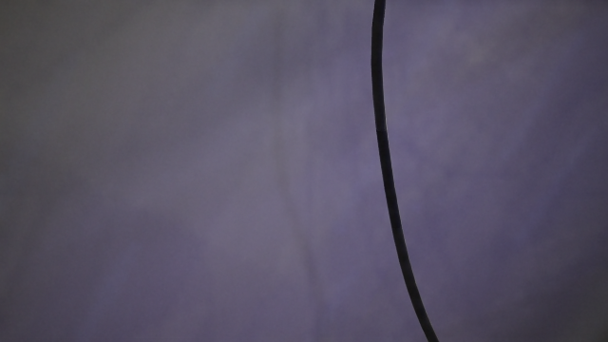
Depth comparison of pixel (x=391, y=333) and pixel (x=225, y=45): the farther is pixel (x=391, y=333).
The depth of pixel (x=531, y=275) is 1146 mm.
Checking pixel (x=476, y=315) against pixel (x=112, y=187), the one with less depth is pixel (x=112, y=187).
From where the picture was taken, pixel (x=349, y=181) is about 955 mm away.
